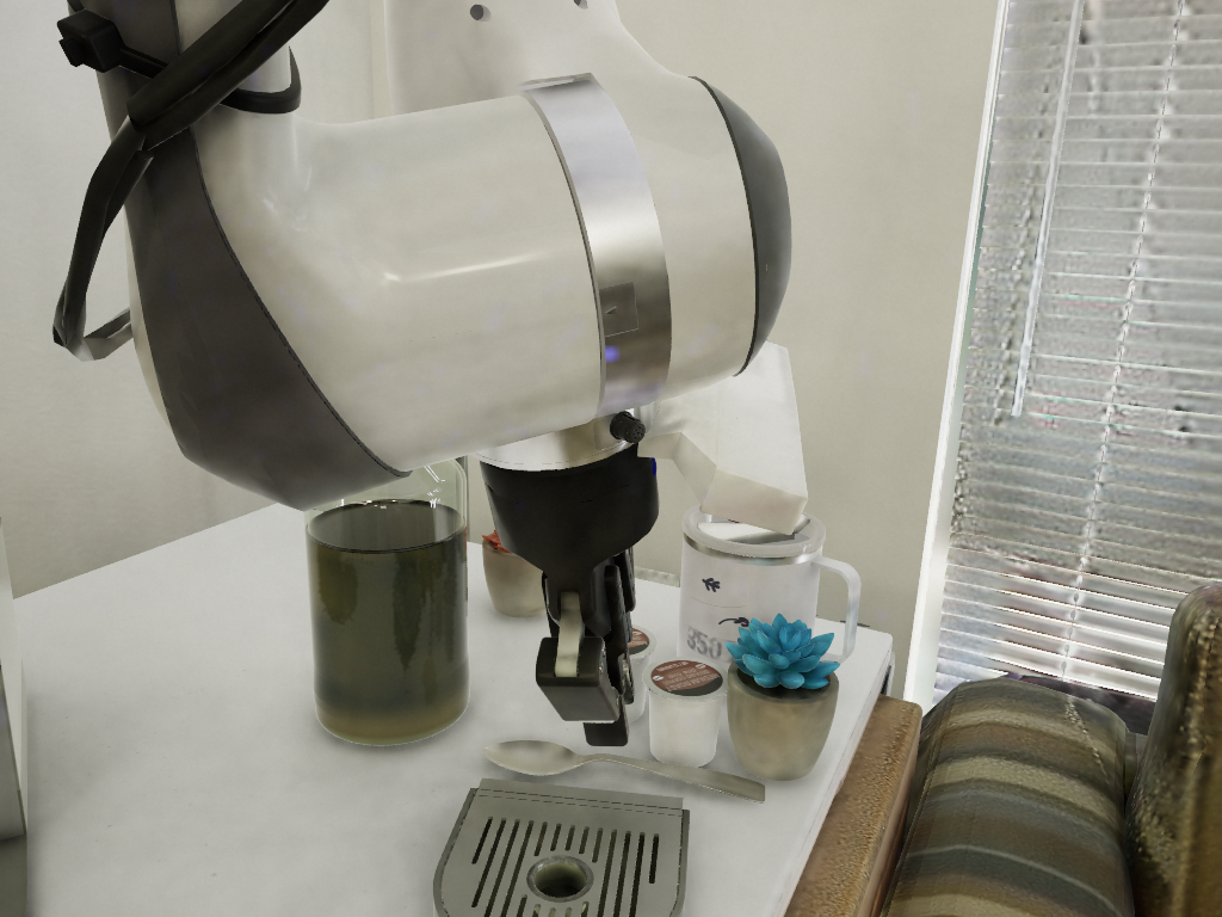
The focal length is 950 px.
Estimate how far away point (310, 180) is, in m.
0.22
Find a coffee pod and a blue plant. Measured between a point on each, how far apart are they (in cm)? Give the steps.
Coffee pod: at (696, 688), depth ≈ 51.6 cm
Blue plant: at (798, 693), depth ≈ 50.6 cm
Difference across the image ≈ 5.4 cm
Depth difference = 51.6 - 50.6 = 1.0 cm
Straight-line distance = √(difference across the image² + depth difference²) = √(5.4² + 1.0²) = 5.5 cm
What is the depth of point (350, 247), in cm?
21.8
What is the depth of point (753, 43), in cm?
101.5
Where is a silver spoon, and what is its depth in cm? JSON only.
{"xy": [554, 758], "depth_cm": 52.4}
